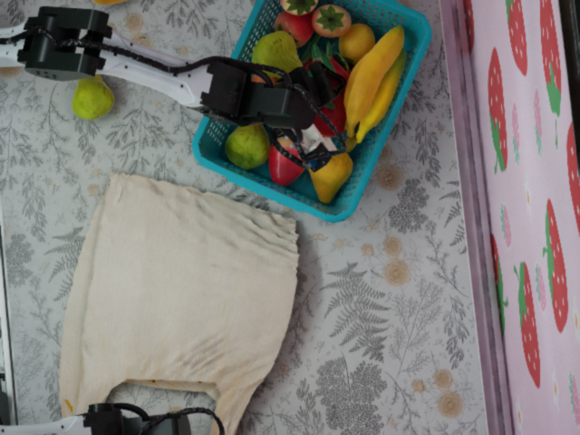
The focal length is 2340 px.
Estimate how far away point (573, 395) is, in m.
2.880
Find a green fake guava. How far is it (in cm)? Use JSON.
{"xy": [244, 151], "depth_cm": 353.4}
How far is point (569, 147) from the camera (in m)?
2.697
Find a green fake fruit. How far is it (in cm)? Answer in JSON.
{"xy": [97, 94], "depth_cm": 354.0}
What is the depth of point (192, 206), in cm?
354.9
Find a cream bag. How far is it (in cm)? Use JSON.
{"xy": [217, 265], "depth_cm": 351.3}
